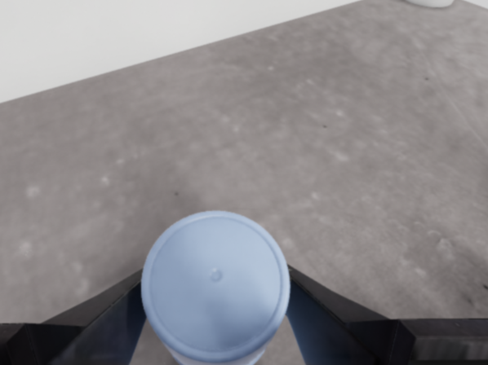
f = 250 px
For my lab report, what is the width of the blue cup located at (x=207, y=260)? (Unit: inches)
Just about 2.1 in.
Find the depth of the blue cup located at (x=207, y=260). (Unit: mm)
Looks like 96 mm.
